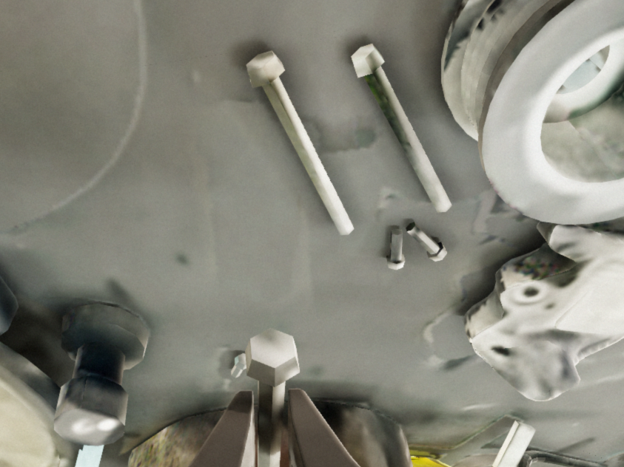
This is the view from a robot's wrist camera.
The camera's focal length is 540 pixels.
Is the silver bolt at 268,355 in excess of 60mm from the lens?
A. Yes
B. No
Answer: A. Yes
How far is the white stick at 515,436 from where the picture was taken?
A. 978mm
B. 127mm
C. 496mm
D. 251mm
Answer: D. 251mm
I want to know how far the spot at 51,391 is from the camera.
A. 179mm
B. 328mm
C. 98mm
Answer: A. 179mm
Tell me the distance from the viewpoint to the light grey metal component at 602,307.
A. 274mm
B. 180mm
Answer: B. 180mm
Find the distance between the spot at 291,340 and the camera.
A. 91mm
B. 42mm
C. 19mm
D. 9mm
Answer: A. 91mm
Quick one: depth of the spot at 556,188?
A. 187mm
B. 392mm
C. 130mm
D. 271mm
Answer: C. 130mm
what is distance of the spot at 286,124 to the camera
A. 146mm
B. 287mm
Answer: A. 146mm
